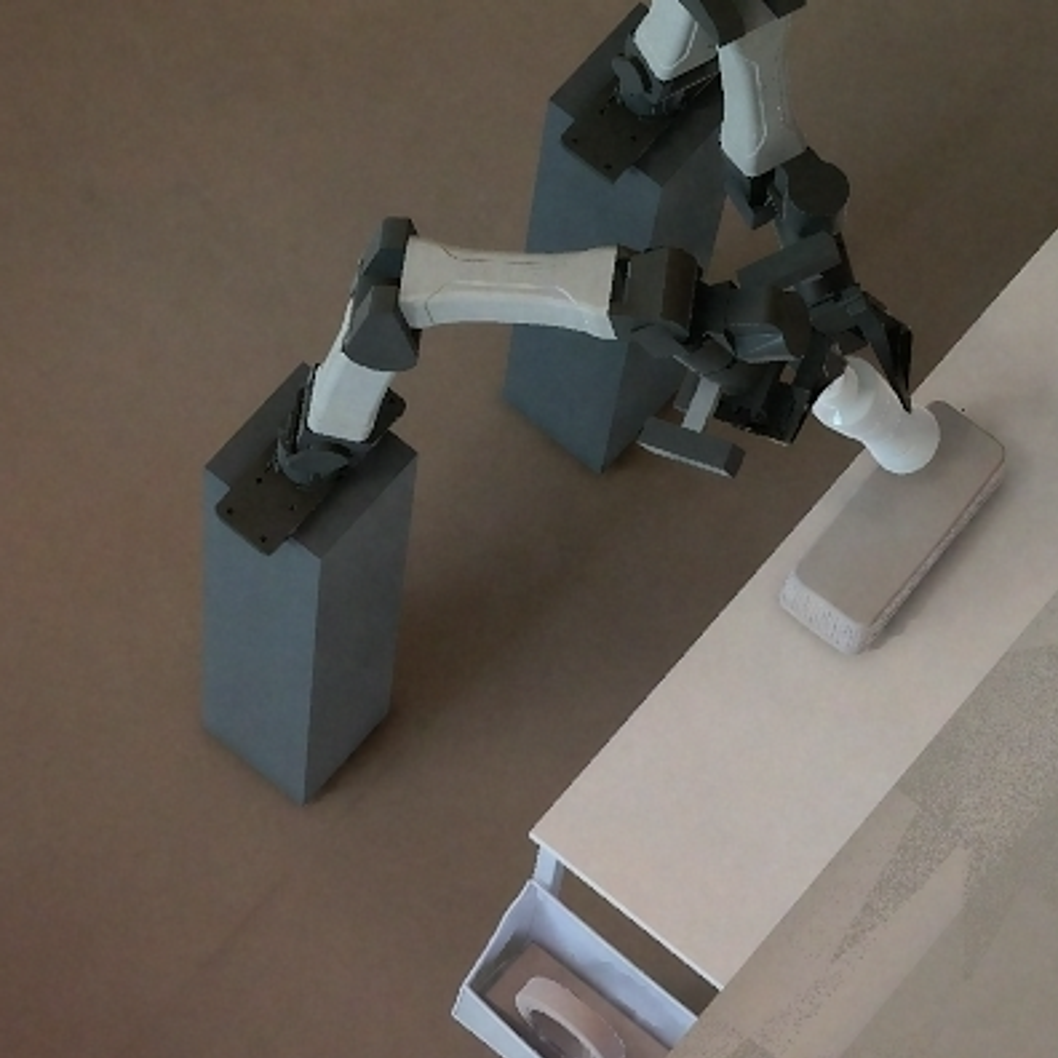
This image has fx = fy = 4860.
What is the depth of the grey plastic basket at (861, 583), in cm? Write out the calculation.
Physical size ≈ 24.7 cm
Edge pixels: (811, 630), (977, 424)
Size in the image = √((977 - 811)² + (630 - 424)²) = 265 px
Depth = focal length · physical size / size in the image = 4860 · 24.7 / 265 = 453.0 cm
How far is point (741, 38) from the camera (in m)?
4.282
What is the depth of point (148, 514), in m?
5.255
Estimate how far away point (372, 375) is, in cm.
422.8
